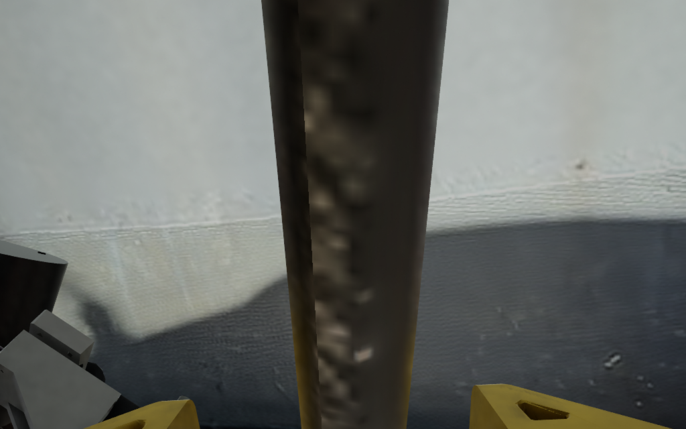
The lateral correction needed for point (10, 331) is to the left.
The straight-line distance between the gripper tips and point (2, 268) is 6.0 inches.
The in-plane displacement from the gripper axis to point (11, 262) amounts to 4.1 inches left and 1.3 inches down.
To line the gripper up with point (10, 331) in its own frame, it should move 4.2 inches left and 2.2 inches down.
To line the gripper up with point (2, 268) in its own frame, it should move 4.2 inches left and 1.3 inches down.
